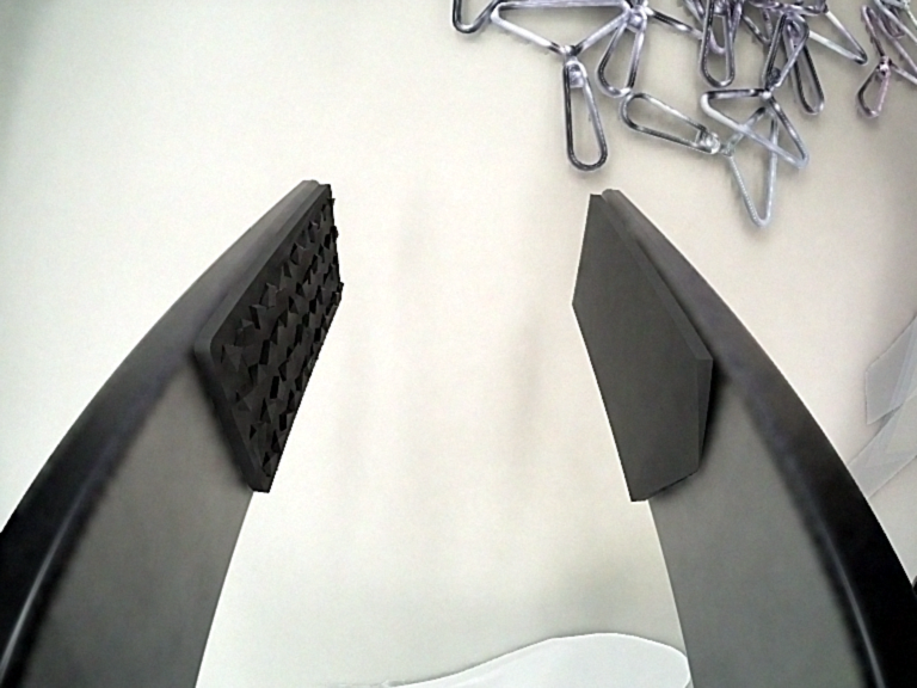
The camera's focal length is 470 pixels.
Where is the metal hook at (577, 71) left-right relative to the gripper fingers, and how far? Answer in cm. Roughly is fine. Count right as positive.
+4

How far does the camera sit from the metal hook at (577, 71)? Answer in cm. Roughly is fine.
13

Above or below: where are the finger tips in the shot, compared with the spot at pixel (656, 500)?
Above

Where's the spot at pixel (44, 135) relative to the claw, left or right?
left

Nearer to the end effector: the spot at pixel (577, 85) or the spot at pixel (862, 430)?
spot at pixel (577, 85)

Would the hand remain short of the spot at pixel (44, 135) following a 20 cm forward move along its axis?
No

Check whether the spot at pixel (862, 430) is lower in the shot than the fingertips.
Yes

